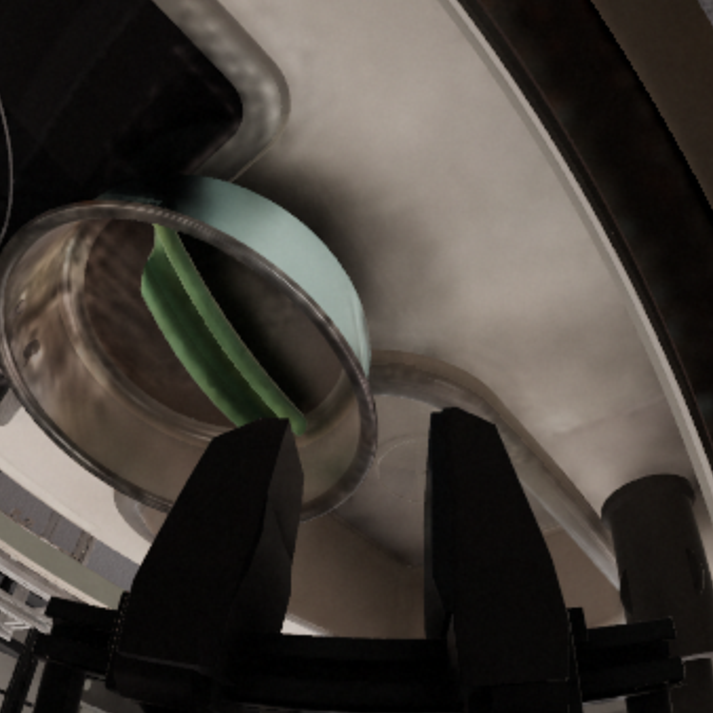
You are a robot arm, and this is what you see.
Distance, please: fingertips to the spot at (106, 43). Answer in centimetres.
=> 10.1
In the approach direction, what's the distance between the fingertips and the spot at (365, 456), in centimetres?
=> 0.8
